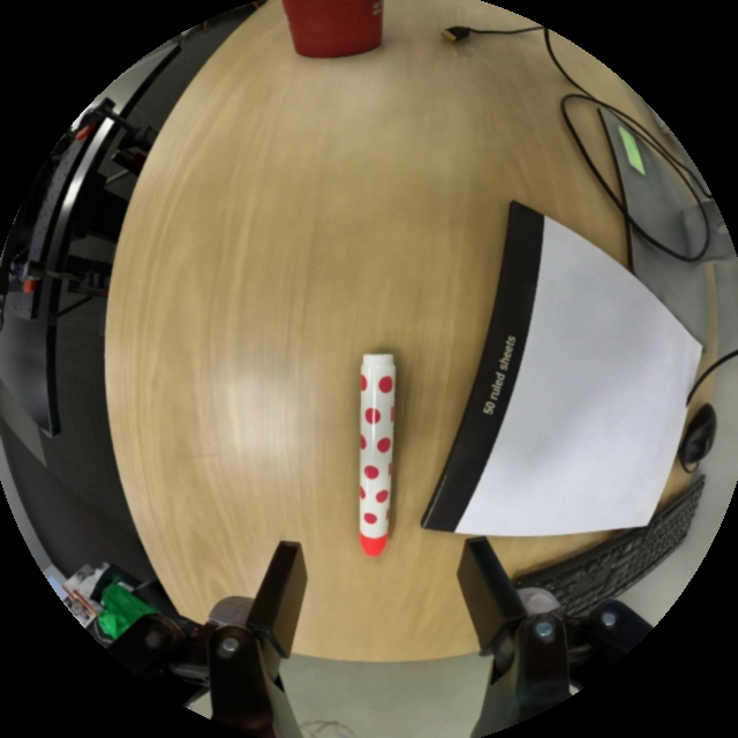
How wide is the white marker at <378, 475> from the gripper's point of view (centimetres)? Approx. 1.6 centimetres.
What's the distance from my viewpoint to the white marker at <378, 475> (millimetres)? Approx. 129 millimetres.
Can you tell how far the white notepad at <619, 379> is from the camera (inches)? Approx. 5.2 inches.
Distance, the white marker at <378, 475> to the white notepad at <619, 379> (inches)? Approx. 7.3 inches.
